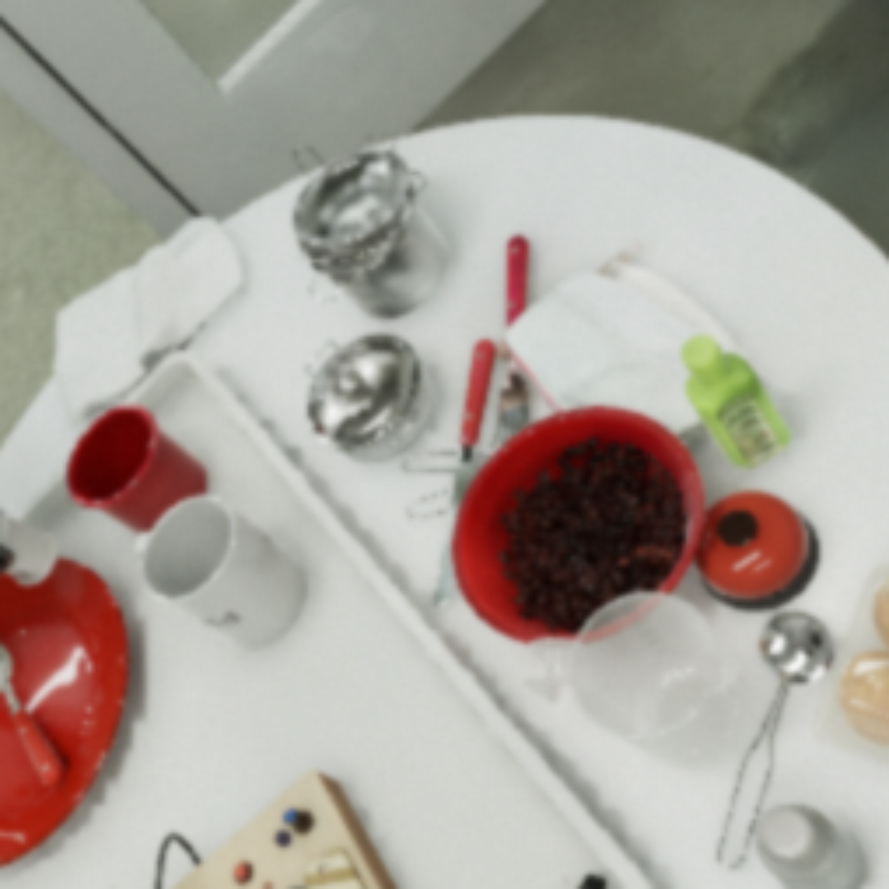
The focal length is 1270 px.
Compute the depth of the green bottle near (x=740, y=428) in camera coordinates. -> 75.0 cm, roughly.
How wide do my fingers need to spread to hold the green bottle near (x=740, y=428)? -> The green bottle near (x=740, y=428): about 3.9 cm.
